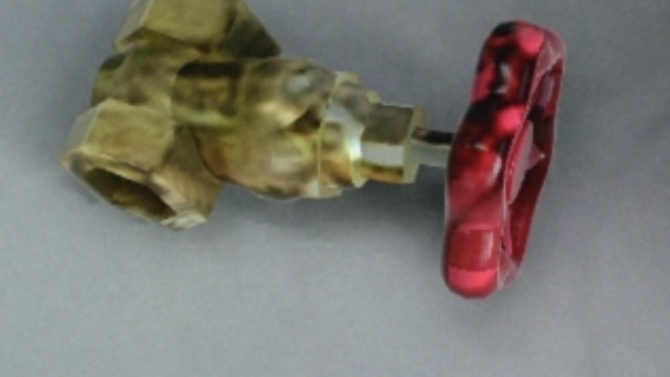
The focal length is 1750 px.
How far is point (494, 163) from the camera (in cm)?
25.3
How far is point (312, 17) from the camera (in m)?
0.317
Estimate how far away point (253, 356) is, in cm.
28.8
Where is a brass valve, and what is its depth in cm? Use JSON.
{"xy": [245, 112], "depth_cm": 28.0}
